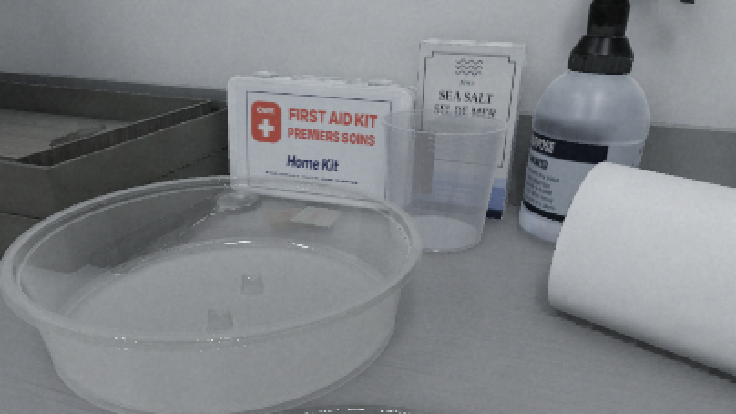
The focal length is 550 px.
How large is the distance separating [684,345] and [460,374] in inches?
5.44

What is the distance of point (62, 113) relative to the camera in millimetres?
743

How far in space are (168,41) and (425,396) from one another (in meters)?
0.584

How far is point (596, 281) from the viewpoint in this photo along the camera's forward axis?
0.350 metres

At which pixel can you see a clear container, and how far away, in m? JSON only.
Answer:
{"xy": [146, 296], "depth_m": 0.401}

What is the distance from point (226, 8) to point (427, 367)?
516 millimetres

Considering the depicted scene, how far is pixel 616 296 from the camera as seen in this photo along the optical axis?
343mm

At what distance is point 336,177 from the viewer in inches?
22.86

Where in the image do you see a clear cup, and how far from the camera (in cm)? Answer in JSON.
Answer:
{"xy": [441, 150], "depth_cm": 45.2}

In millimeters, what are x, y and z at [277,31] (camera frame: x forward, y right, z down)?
(660, -105, -203)

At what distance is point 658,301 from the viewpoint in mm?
327

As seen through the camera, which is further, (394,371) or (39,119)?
(39,119)

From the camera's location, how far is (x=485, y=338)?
1.196 ft

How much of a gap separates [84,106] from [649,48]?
0.669 metres

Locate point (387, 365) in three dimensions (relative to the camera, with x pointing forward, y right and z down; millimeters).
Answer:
(334, 12, 98)

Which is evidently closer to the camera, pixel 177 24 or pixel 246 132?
pixel 246 132

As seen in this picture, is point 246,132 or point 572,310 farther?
point 246,132

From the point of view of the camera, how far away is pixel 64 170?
0.426m

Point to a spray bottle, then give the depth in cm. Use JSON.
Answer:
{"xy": [582, 103], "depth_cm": 47.1}

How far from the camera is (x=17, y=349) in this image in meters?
0.343
